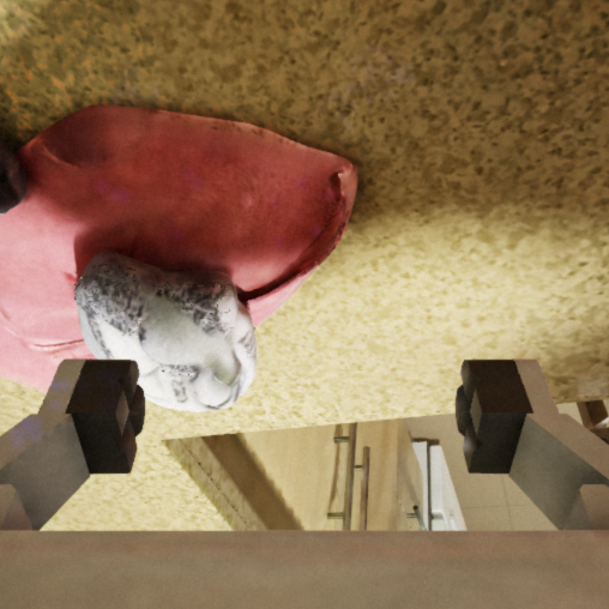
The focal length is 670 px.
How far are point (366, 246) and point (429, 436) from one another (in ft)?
5.640

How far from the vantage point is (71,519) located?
600 millimetres

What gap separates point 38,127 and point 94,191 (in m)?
0.037

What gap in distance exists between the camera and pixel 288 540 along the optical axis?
93 millimetres

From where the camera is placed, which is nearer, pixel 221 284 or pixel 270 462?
pixel 221 284

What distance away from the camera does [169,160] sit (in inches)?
11.78

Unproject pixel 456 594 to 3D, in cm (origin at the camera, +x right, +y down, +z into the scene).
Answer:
(1.9, 3.7, 8.5)

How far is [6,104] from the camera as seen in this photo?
29.6cm

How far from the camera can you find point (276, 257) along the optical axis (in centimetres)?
32.7

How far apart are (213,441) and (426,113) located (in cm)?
45.2

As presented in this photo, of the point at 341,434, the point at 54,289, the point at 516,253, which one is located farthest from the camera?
the point at 341,434

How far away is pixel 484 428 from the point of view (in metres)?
0.126

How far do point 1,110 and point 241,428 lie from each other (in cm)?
25.6

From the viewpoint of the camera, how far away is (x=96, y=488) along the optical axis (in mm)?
552

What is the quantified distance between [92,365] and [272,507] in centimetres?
67.4

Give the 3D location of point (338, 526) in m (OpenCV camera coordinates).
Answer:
(0.052, 0.339, 1.012)

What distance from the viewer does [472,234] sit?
32.0cm

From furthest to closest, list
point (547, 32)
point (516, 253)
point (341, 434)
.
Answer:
point (341, 434) > point (516, 253) > point (547, 32)

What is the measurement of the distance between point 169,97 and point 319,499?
755 millimetres

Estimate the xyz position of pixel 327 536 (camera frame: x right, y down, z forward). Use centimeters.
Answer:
(0.3, 3.3, 9.3)

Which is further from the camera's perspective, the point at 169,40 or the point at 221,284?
the point at 221,284

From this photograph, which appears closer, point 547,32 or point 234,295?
point 547,32

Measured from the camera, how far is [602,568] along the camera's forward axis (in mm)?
88
